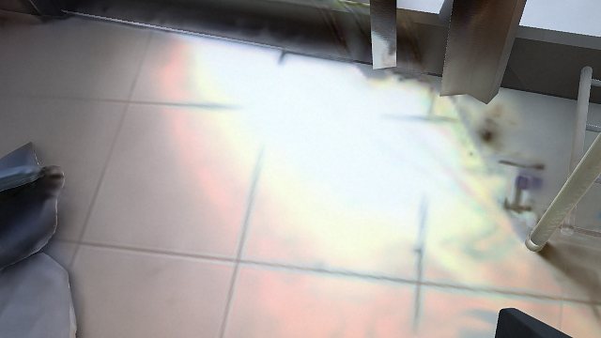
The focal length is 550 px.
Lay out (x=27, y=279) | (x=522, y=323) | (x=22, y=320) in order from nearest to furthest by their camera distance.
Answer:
(x=522, y=323), (x=22, y=320), (x=27, y=279)

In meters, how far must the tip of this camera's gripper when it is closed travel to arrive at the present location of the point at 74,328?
0.90

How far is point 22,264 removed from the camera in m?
0.96

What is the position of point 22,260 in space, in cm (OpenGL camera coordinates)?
(-49.1, -16.1, -96.6)

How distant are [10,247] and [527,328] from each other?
3.354 feet

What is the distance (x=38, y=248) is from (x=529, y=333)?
1009 millimetres

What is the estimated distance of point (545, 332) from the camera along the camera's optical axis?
0.310 ft

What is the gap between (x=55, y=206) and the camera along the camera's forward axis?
38.79 inches

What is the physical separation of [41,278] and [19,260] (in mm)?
62

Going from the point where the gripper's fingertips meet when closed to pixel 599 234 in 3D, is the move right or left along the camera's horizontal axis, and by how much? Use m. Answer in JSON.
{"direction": "right", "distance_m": 0.443}

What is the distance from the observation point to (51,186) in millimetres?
967

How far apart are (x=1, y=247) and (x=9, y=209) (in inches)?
2.62

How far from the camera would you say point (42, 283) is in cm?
93.3

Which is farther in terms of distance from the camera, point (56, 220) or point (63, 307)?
point (56, 220)

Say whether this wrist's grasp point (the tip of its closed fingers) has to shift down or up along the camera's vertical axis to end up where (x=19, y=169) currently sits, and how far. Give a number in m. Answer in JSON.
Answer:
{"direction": "up", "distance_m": 0.036}

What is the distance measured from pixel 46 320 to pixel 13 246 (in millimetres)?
162

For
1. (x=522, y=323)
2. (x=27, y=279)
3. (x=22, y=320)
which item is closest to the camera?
(x=522, y=323)

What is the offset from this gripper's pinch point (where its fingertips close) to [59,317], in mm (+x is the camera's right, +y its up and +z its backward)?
(-385, -204, -774)

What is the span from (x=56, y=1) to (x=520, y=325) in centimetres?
131.7

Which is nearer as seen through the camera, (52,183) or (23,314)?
(23,314)

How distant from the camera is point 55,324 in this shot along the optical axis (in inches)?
34.46

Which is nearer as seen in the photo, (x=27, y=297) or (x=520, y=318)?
(x=520, y=318)

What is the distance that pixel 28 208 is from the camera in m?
0.97

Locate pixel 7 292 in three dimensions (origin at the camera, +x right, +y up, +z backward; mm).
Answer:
(-493, -207, -920)

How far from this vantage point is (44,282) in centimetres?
93.5

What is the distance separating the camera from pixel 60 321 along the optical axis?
88.0 centimetres

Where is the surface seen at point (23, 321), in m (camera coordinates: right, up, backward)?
(-0.443, -0.244, -0.877)
